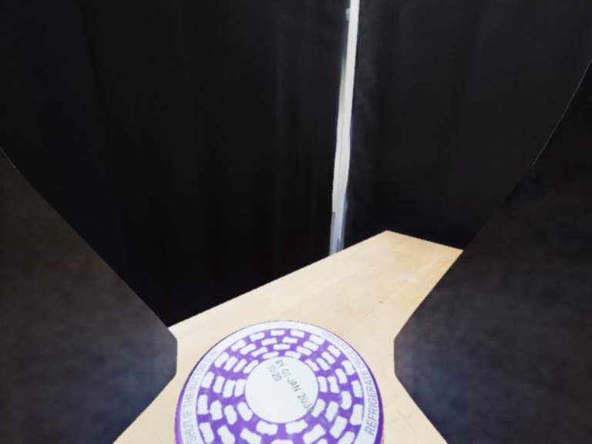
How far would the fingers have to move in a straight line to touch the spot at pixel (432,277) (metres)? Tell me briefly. That's about 0.429m.
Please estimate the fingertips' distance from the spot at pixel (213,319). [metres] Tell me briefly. The gap is 0.265m.
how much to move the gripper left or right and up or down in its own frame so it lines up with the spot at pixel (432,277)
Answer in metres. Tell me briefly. Move 0.241m to the right and 0.030m down.
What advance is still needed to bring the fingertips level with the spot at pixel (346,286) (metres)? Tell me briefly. 0.318m in the pointing direction.
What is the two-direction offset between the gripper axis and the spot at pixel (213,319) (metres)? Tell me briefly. The gripper should go 0.100m to the left and 0.065m down.
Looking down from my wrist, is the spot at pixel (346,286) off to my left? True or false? False.
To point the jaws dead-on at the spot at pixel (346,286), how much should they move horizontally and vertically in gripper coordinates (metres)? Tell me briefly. Go 0.084m to the right and 0.039m down.
